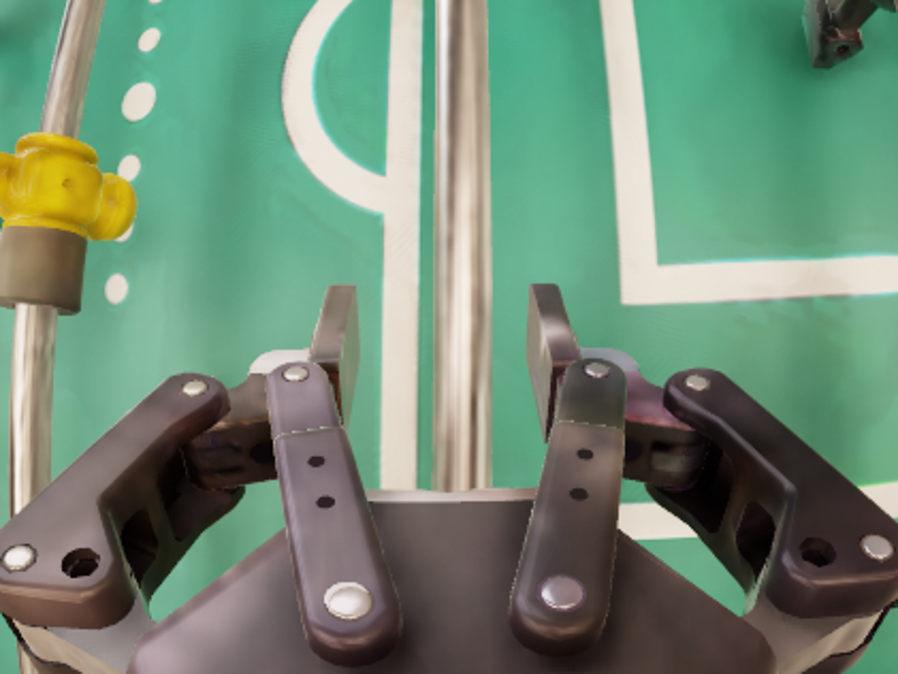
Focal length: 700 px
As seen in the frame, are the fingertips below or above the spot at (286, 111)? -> Below
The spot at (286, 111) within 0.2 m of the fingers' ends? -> Yes
